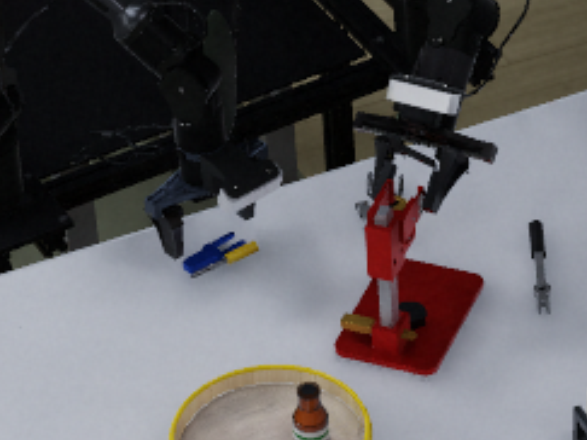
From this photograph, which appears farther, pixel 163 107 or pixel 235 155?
pixel 163 107

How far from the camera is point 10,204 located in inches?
157.99

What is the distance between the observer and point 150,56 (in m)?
3.75

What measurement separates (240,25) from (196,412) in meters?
0.81

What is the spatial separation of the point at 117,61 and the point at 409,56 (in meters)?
0.37

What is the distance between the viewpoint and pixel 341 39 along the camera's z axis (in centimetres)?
431.0

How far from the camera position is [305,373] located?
3.68 metres

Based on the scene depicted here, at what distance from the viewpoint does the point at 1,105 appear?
3.94m

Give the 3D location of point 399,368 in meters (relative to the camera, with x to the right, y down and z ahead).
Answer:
(0.116, 0.162, 3.761)

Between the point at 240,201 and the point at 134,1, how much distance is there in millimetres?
249

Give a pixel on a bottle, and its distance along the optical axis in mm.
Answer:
(312, 429), 3600 mm

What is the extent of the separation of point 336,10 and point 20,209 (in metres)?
0.56

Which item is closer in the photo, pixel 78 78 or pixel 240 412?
pixel 240 412

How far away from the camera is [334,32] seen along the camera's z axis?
4322 millimetres

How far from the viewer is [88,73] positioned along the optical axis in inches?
168.69

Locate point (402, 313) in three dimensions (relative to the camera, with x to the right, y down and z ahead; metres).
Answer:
(0.119, 0.102, 3.773)

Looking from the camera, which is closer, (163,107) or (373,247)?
(373,247)

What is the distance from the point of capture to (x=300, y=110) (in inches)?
166.97
